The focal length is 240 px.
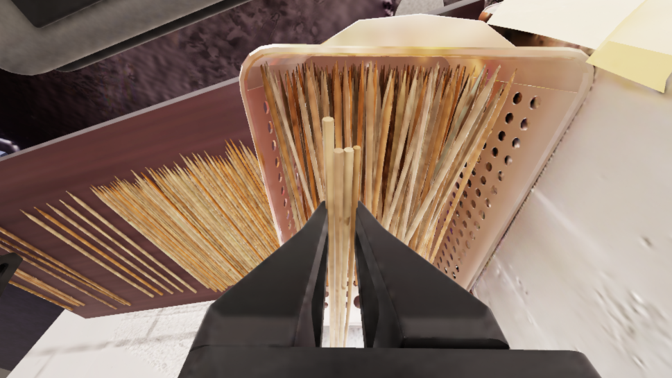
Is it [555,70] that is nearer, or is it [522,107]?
[555,70]

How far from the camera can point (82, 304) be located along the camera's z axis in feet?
1.440

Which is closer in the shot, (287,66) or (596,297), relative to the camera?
(596,297)

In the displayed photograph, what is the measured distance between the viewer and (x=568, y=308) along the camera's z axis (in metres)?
0.136

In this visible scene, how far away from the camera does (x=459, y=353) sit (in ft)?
0.136

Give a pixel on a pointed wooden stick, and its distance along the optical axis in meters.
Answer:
(310, 92), 0.121 meters

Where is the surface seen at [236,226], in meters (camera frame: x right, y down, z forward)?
(-0.127, 0.048, 0.306)

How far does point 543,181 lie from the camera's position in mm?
138

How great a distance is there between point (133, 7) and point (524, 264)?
495 mm

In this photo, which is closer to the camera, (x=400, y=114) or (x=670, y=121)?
(x=670, y=121)

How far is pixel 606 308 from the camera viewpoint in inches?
4.43

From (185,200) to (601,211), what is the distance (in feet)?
1.104

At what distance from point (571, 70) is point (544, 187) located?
0.062 metres

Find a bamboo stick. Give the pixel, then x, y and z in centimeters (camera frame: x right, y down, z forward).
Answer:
[243,268], at (-14.2, 12.0, 36.4)

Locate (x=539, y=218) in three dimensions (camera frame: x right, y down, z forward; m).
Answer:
(0.119, 0.018, 0.146)

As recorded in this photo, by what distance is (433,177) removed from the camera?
16.3cm

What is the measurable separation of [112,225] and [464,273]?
0.411 m

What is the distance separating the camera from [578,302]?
0.128m

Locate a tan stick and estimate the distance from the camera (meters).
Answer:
[347,164], 0.090 meters

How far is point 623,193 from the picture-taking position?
0.096m
